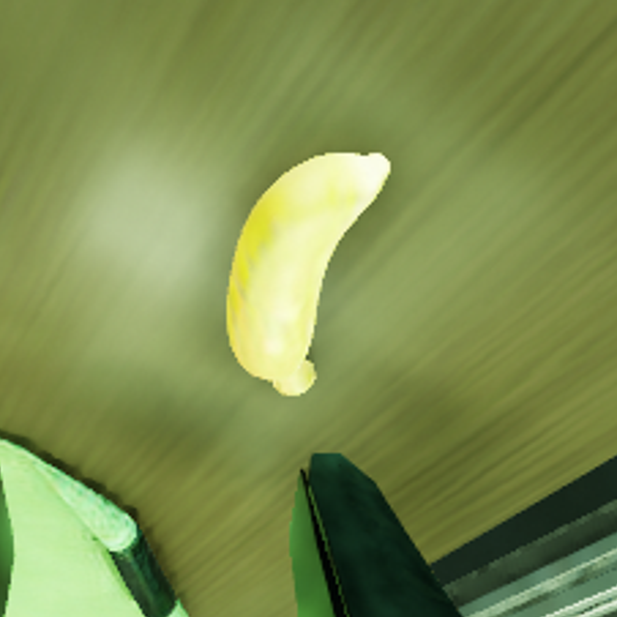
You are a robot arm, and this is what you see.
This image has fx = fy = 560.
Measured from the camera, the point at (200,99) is 0.108 meters away.
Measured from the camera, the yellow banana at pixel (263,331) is 0.120 meters away.
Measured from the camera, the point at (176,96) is 0.106 meters away.
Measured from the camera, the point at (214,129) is 0.112 meters away.
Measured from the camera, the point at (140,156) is 0.112 meters away.
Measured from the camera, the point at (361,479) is 0.100 meters away.
